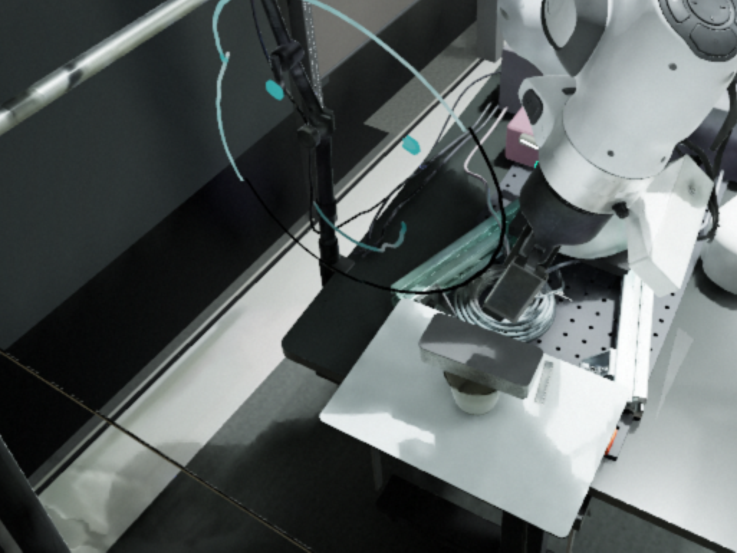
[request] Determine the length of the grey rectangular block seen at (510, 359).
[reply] Roughly 5.2 inches
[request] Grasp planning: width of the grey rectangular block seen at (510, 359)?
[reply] Roughly 2.3 inches
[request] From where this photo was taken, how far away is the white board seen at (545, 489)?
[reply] Roughly 36.2 inches
